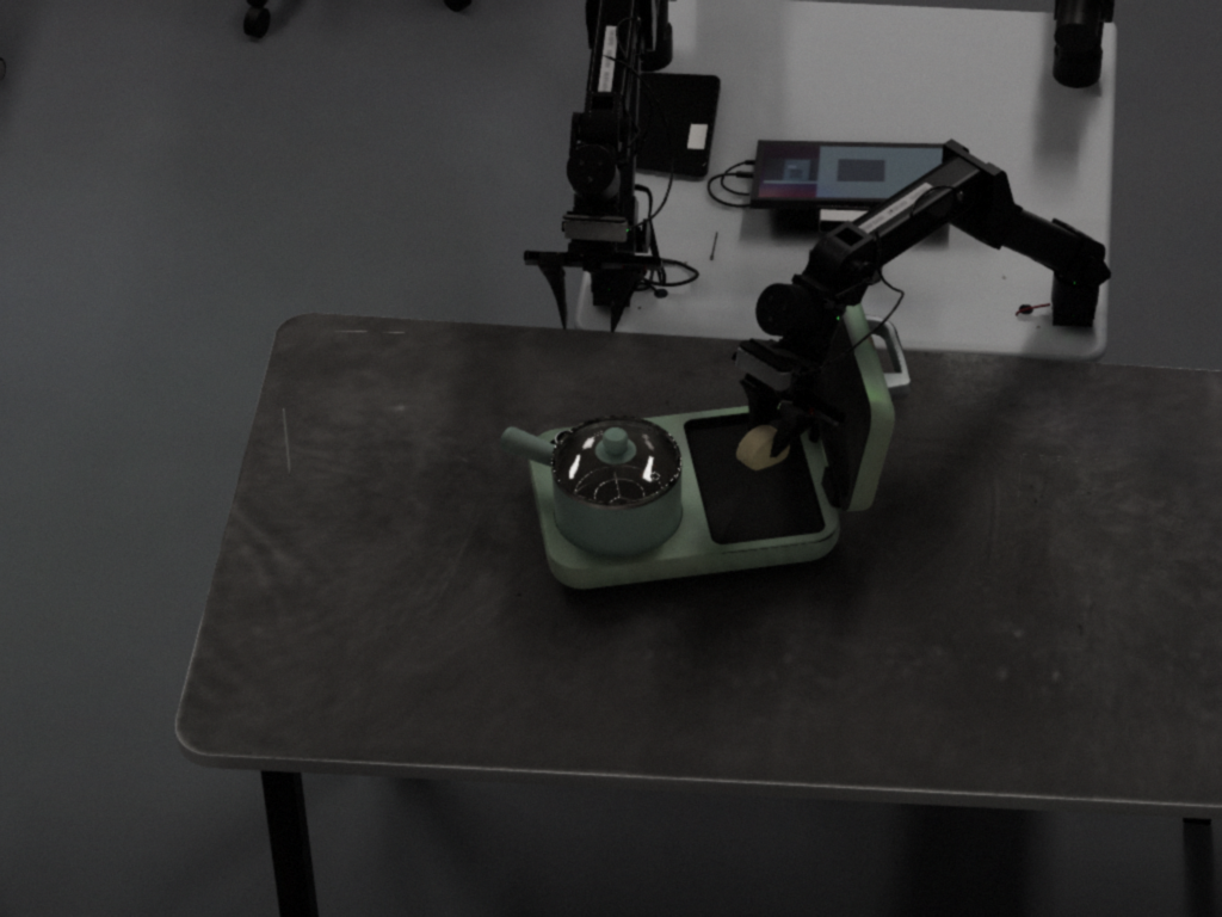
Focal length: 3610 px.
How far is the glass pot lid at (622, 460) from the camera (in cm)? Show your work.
Physical size ≈ 15.7 cm
Endpoints: (551, 460), (681, 460)
Size in the image = 681 - 551 = 130 px
Depth = focal length * physical size / size in the image = 3610 * 15.7 / 130 = 436.0 cm
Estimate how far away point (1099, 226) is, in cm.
486.3
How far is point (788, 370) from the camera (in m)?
4.22
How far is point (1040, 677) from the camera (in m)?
4.27
